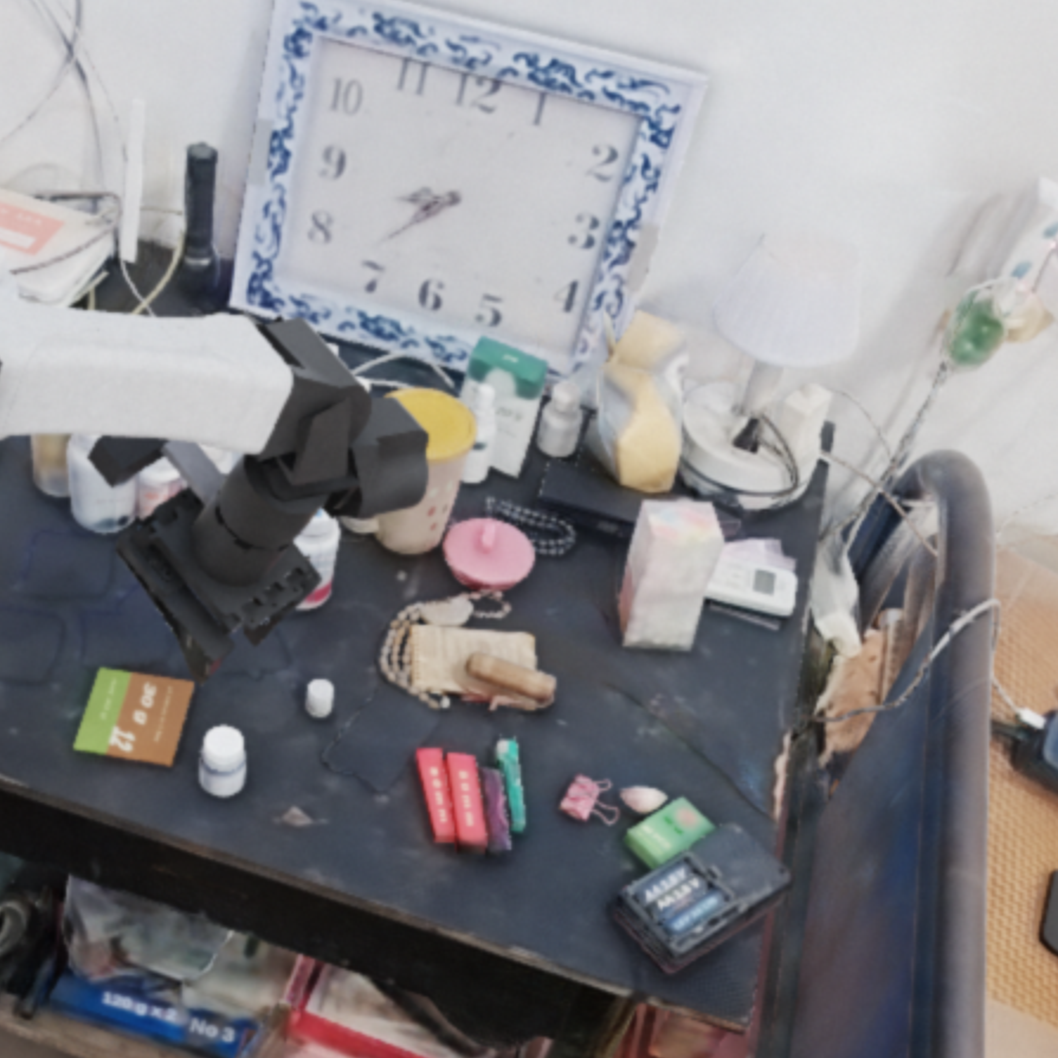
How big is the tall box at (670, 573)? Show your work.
Physical size ≈ 12.3 cm
Edge pixels: (656, 648), (685, 502)
Size in the image = √((685 − 656)² + (648 − 502)²) = 149 px
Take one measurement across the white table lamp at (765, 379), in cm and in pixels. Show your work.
Physical size ≈ 24.9 cm
Edge pixels: (723, 504), (818, 224)
Size in the image = √((818 − 723)² + (504 − 224)²) = 296 px
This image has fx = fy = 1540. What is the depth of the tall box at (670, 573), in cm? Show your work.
Depth = focal length × physical size / size in the image = 1540 × 12.3 / 149 = 127.1 cm
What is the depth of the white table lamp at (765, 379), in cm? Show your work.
Depth = focal length × physical size / size in the image = 1540 × 24.9 / 296 = 129.5 cm
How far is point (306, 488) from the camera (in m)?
0.903
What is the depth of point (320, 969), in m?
1.448
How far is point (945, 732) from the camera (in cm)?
102.4
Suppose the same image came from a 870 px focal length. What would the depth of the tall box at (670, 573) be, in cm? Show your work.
Depth = focal length × physical size / size in the image = 870 × 12.3 / 149 = 71.8 cm
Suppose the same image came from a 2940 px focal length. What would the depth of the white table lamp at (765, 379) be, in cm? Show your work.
Depth = focal length × physical size / size in the image = 2940 × 24.9 / 296 = 247.3 cm
